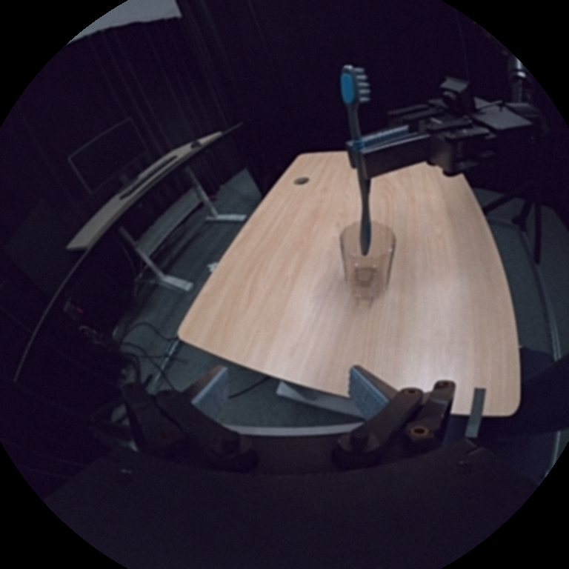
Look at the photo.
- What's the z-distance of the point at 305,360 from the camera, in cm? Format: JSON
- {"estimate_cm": 30.3}
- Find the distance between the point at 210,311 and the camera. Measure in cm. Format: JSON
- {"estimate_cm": 40.7}
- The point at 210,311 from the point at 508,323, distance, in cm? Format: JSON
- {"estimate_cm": 52.9}
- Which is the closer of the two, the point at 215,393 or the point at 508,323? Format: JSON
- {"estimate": "point at 215,393"}
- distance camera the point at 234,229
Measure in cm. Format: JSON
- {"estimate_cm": 175.8}
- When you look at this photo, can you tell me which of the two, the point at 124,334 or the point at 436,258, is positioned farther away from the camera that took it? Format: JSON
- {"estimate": "point at 124,334"}
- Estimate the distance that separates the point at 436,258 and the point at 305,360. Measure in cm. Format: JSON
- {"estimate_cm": 29.4}
